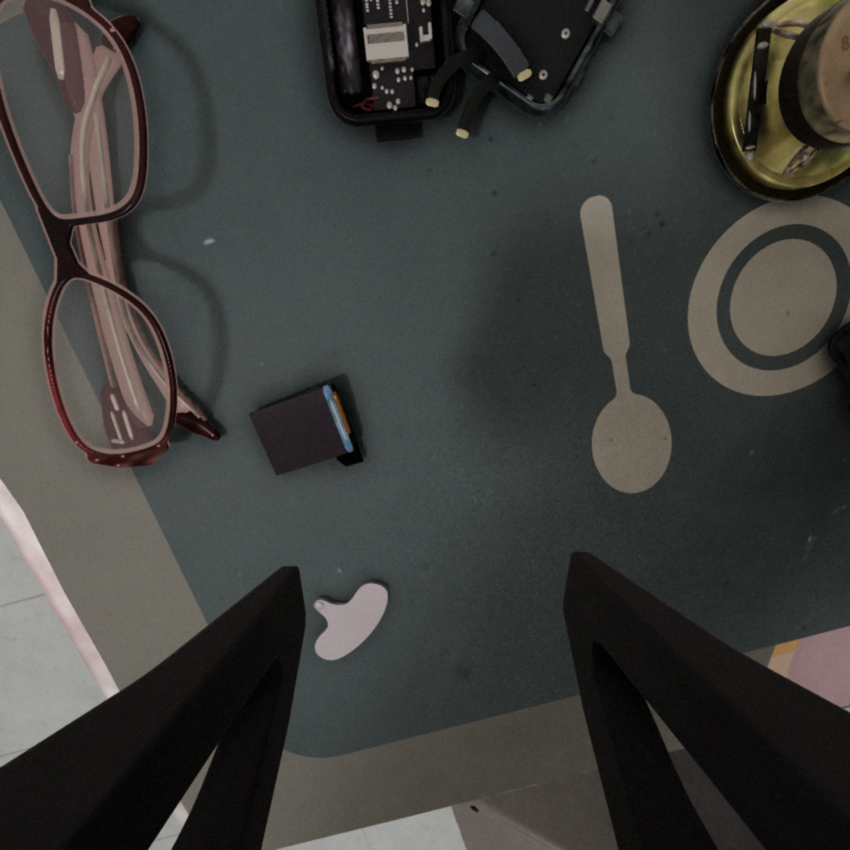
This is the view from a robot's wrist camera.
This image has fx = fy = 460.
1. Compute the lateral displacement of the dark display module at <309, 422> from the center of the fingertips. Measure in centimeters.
4.3 cm left
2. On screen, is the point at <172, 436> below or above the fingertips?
above
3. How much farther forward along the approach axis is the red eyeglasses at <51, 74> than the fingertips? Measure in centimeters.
around 8.5 cm
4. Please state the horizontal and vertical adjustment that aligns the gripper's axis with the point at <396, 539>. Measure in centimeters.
1.3 cm left and 5.7 cm down
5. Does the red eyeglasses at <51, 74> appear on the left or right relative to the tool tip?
left
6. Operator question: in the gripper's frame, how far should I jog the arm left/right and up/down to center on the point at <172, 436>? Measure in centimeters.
9.4 cm left and 1.2 cm down
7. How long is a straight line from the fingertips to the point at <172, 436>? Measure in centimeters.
around 12.8 cm
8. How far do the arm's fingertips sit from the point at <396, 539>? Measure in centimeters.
around 10.1 cm
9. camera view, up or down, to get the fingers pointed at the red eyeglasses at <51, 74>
up
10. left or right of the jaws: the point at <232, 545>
left
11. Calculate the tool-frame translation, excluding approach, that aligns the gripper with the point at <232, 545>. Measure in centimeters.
7.8 cm left and 5.7 cm down
